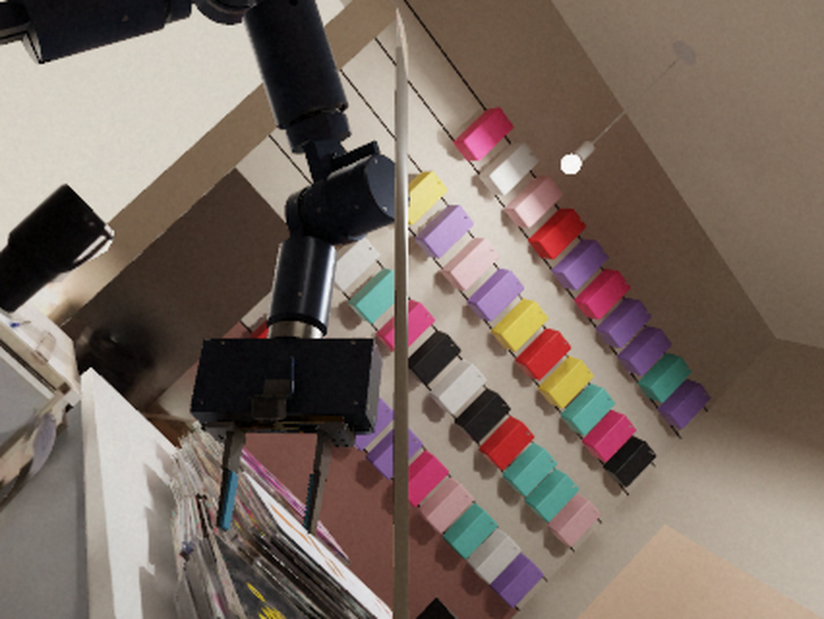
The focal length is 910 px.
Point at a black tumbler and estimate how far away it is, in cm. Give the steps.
Pixel: (6, 281)
Edges: (16, 226), (63, 278)
Size in the image = √((63 - 16)² + (278 - 226)²) = 70 px
Actual size ≈ 10.5 cm
Distance from the camera = focal length · actual size / size in the image = 910 · 10.5 / 70 = 136.5 cm
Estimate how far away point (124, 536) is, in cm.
88.1
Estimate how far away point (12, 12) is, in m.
0.793
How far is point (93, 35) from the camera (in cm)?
83.1
